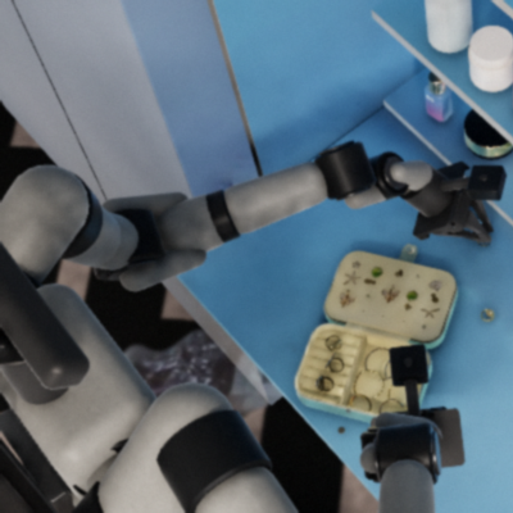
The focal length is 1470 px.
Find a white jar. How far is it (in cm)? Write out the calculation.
Location: (491, 42)
Edge pixels: (492, 25), (492, 92)
Apparent size = 92 - 25 = 67 px
Real size ≈ 8.2 cm
Depth = focal length · real size / apparent size = 1470 · 8.2 / 67 = 179.9 cm
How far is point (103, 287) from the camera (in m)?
2.780
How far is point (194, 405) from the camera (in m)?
1.313
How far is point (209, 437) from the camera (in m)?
1.296
